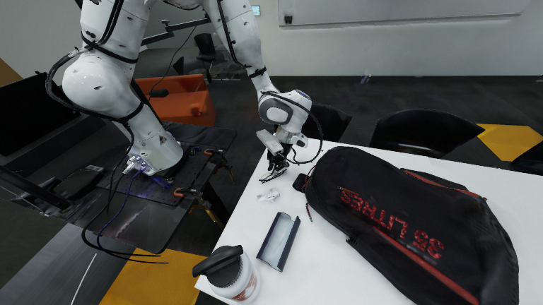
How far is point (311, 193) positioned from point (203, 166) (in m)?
0.457

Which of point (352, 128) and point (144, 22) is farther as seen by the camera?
point (352, 128)

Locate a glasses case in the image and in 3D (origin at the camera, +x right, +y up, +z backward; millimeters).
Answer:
(277,241), at (20, -304, -569)

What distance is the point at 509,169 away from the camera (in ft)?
3.280

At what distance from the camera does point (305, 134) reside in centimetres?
118.7

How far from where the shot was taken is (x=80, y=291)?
3.655 ft

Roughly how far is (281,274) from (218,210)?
570mm

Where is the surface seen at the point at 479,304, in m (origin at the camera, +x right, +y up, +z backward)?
(0.422, -0.310, -0.341)

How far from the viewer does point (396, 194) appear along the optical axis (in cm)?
50.1

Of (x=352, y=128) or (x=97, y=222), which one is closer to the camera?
(x=97, y=222)

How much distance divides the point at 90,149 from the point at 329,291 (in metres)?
1.236

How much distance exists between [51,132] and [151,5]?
964mm

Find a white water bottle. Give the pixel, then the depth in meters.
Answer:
(245,290), 0.364 meters

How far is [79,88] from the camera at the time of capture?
370 millimetres

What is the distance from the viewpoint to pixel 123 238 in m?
0.538

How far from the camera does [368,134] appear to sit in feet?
6.529

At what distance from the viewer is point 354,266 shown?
507 mm

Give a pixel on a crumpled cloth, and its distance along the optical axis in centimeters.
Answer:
[271, 196], 67.6 centimeters

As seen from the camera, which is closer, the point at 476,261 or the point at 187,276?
the point at 476,261

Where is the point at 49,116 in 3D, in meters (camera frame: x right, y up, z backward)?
(-1.088, 0.175, -0.820)
